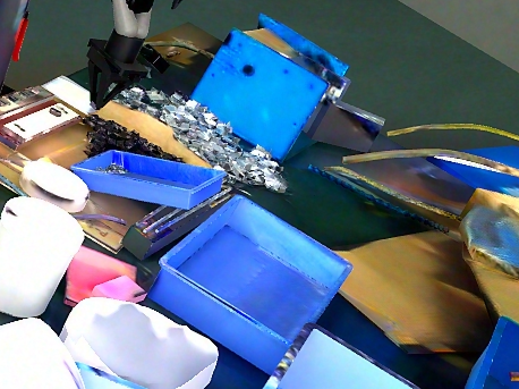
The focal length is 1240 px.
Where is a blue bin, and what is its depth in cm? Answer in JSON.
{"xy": [172, 184], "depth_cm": 205.8}
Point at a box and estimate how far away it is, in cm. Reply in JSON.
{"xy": [301, 108], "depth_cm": 249.9}
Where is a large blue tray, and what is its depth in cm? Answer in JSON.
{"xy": [269, 278], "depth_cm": 202.9}
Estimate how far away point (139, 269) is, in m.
1.853
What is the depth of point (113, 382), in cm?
144.0
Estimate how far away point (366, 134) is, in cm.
279.1
